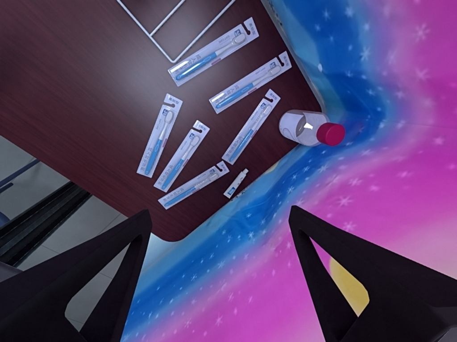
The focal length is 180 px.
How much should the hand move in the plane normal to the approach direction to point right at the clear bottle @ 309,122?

right 7.8 inches / down 0.7 inches

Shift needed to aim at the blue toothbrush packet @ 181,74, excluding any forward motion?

left 3.4 inches / up 3.0 inches

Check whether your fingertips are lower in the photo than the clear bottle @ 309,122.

yes

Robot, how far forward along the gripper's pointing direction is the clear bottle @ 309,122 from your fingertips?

about 11.9 inches

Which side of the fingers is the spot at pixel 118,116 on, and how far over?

left 9.7 inches

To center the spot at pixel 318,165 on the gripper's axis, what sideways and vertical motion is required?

right 8.0 inches / down 3.6 inches

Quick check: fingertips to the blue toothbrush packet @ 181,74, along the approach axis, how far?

about 15.2 inches

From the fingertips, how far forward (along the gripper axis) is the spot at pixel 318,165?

about 9.4 inches

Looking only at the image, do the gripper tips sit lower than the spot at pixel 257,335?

no

